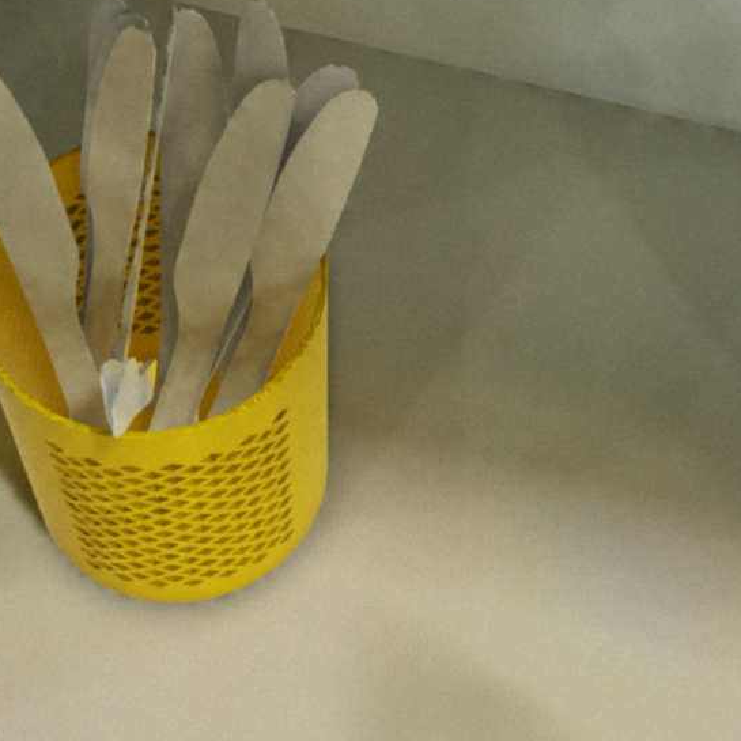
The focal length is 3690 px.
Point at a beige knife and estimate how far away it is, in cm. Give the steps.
Location: (317, 165)
Endpoints: (255, 242), (317, 267)
Span in pixels = √((317 - 255)² + (267 - 242)²) = 67 px
Real span ≈ 1.8 cm
Depth = focal length × real span / span in pixels = 3690 × 1.8 / 67 = 99.1 cm
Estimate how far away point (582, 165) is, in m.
1.11
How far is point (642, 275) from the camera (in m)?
1.09
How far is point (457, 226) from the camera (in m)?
1.10
